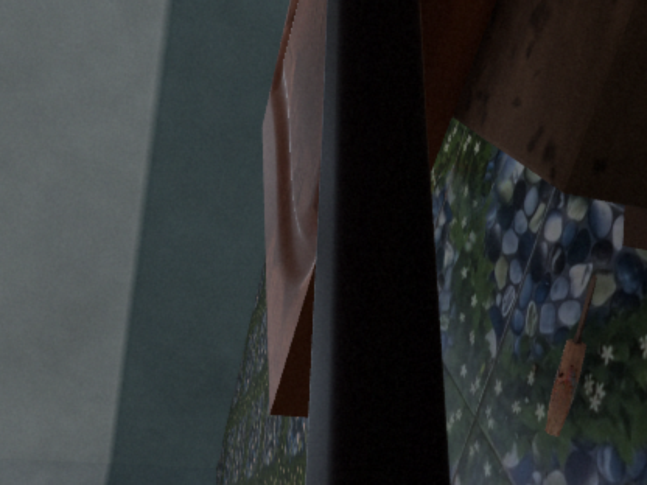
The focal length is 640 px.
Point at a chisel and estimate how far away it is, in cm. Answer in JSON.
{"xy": [554, 415], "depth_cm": 74.4}
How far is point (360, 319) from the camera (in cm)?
8.1
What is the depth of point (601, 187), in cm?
9.5
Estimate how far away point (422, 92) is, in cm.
9.7
